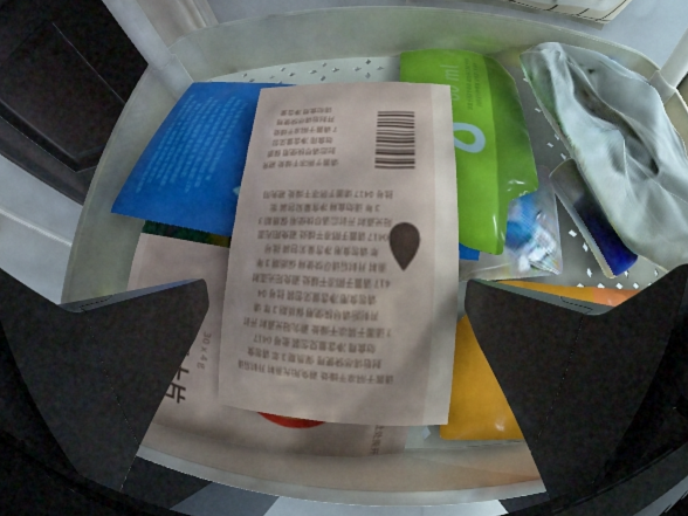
Prompt: How far is the pale pink packet located at (357,266) from where the picture was taken?
(A) 4.0in (B) 2.3in
Response: A

Prompt: Tell me the distance from the viewpoint to the spot at pixel (438,38).
(A) 1.3in (B) 5.9in (C) 2.8in (D) 12.5in
Response: B

Prompt: Let me know the depth of the grey bag located at (645,140).
(A) 8.2in (B) 3.8in
Response: B

Prompt: Camera-to-dark blue tube located at (602,238) range?
(A) 1.1in (B) 2.1in (C) 4.2in (D) 8.3in
Response: C

Prompt: Tell me how far into the scene the spot at pixel (245,155) sits, measured from the camera.
(A) 2.1in (B) 3.3in (C) 5.3in
Response: C

Prompt: Need depth of the spot at pixel (386,433) from the camera.
(A) 4.2in (B) 7.6in (C) 2.3in
Response: A

